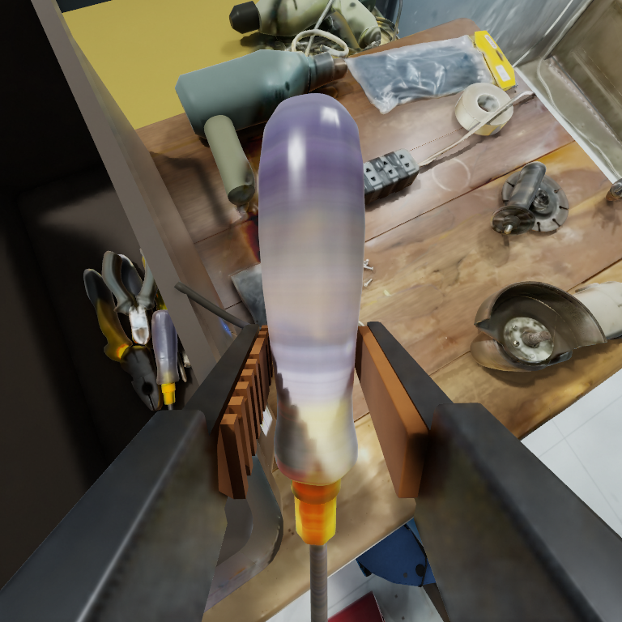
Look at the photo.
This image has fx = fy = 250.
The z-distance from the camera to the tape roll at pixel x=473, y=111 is 415 mm.
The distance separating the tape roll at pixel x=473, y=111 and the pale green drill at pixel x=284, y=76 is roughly 317 mm.
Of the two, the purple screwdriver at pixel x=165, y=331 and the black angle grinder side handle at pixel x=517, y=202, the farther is the black angle grinder side handle.
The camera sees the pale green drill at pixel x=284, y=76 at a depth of 361 mm.
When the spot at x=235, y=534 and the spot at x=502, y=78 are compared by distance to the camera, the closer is the spot at x=235, y=534.
